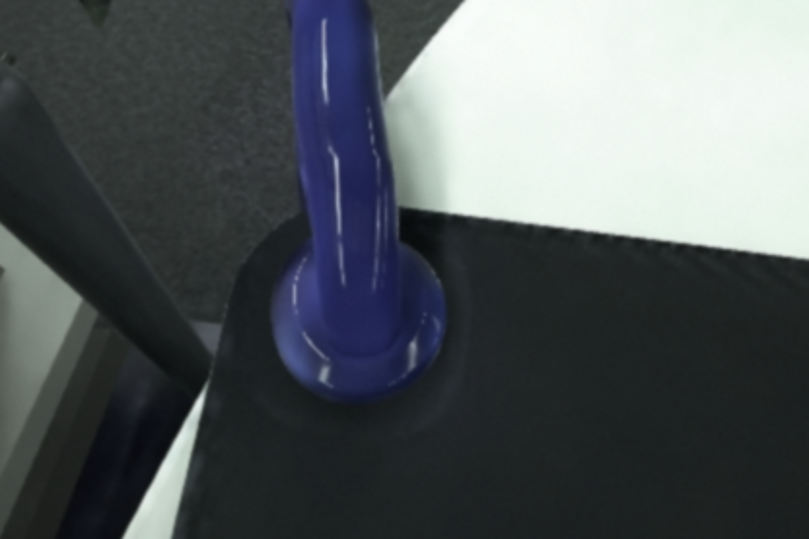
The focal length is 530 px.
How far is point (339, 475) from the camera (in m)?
0.081
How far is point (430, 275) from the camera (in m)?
0.096
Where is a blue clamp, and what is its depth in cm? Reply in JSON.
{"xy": [333, 292], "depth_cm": 7.8}
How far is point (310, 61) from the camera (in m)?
0.084
